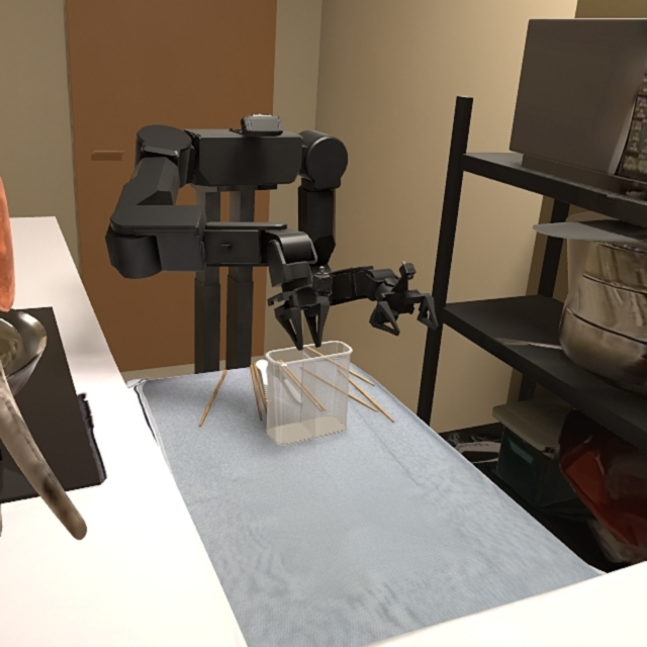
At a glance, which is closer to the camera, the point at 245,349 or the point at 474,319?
the point at 474,319

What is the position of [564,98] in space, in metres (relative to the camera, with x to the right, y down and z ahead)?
(0.470, -0.438, 1.408)

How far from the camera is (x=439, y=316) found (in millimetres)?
1872

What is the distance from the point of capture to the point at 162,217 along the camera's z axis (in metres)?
1.30

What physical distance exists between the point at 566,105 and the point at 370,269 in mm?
568

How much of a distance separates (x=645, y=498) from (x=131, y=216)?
1.13 meters

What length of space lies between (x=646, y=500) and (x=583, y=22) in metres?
0.93

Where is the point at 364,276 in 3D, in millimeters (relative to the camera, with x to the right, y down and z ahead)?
(95, -110, 1684)

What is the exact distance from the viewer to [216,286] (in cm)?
189.8

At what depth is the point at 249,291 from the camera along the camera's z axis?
195.1cm

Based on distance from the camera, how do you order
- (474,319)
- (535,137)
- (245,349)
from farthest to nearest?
(245,349) → (474,319) → (535,137)

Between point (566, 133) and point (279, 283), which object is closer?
point (279, 283)

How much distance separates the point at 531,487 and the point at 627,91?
92.7 centimetres

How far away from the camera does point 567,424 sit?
165.2 cm

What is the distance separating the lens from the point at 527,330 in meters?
1.75

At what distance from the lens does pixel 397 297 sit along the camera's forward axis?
163.1 centimetres

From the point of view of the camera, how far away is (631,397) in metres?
1.43

